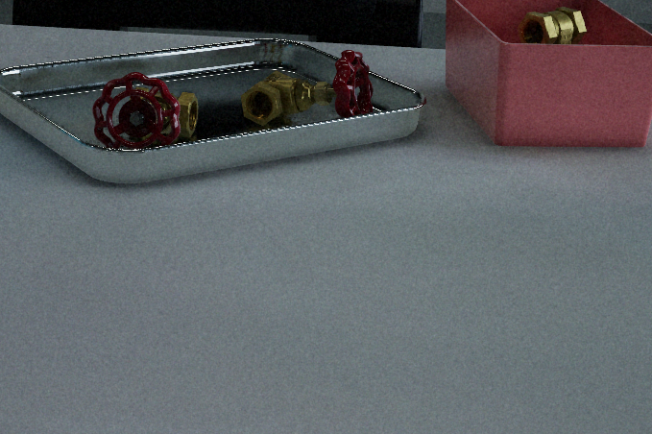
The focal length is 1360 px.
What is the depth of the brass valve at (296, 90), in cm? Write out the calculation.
Actual size ~ 7.8 cm
Edge pixels: (241, 99), (368, 79)
Size in the image = sqrt((368 - 241)**2 + (99 - 79)**2) = 129 px
Depth = focal length * actual size / size in the image = 1360 * 7.8 / 129 = 82.2 cm
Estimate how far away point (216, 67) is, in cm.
92.7
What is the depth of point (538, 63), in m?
0.801
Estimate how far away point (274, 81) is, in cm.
82.7
